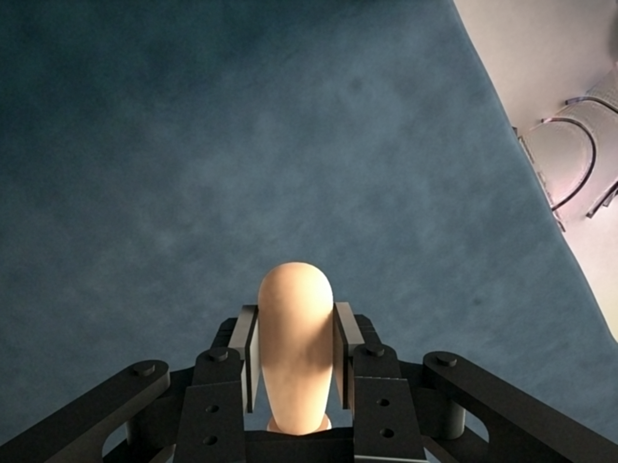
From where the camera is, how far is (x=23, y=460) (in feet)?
0.238

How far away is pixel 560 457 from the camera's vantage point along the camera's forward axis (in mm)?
73

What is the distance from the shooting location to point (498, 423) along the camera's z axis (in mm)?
85

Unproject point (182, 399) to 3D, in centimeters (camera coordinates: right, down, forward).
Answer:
(-3.3, 4.3, 10.1)

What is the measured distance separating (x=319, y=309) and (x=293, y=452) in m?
0.065

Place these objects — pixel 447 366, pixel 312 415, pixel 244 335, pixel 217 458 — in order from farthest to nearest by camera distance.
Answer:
pixel 312 415, pixel 244 335, pixel 447 366, pixel 217 458

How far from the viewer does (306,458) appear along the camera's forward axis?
0.074 meters

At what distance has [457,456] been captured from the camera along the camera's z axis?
98mm

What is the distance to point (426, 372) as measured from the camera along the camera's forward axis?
4.10 inches

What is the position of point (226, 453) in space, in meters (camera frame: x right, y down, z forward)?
(-0.014, 0.038, 0.067)

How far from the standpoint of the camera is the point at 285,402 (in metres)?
0.142

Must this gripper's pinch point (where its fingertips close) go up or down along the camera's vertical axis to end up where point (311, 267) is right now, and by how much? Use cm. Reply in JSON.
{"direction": "up", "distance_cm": 2.6}

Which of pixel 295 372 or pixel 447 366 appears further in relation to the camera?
pixel 295 372

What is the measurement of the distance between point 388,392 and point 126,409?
59 millimetres

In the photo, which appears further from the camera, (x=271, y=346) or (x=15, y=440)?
(x=271, y=346)

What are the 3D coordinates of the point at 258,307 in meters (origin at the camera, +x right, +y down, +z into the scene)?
(-0.019, 0.028, 0.146)

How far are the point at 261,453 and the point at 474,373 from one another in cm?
5.7

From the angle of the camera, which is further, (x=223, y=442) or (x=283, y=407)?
(x=283, y=407)

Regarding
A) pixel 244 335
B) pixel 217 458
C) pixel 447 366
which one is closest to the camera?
pixel 217 458

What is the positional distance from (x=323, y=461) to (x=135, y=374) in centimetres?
5.5

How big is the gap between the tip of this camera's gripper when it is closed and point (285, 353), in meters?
0.012

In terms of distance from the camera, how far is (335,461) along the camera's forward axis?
0.073 metres

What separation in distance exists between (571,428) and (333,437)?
4.9 cm

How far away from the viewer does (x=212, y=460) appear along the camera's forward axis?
66 mm

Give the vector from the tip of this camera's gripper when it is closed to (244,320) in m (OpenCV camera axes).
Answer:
(-0.018, -0.008, -0.013)

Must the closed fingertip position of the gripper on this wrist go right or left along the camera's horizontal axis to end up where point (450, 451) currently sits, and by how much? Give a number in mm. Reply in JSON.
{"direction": "right", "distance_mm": 41}

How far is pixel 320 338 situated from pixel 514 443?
70 mm
